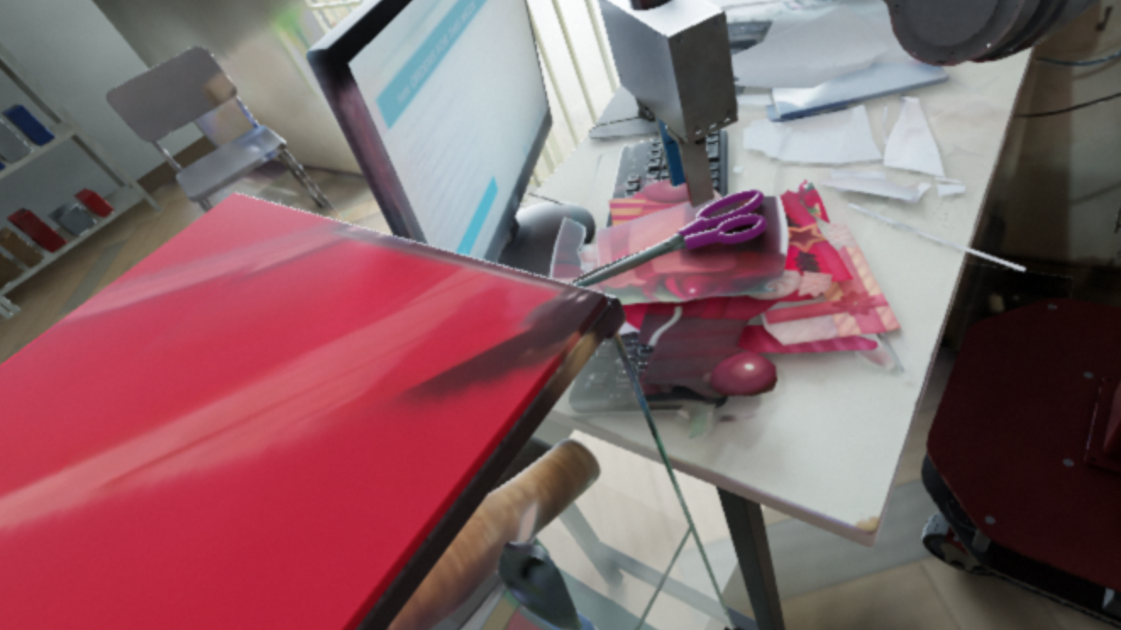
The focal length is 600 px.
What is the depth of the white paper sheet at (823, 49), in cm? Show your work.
Actual size ≈ 19.5 cm
Edge pixels: (742, 86), (871, 28)
Size in the image = √((871 - 742)² + (86 - 28)²) = 141 px
Distance from the camera = focal length · actual size / size in the image = 600 · 19.5 / 141 = 83.0 cm
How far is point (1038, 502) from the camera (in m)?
0.88
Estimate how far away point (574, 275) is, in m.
0.65
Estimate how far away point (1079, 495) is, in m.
0.87
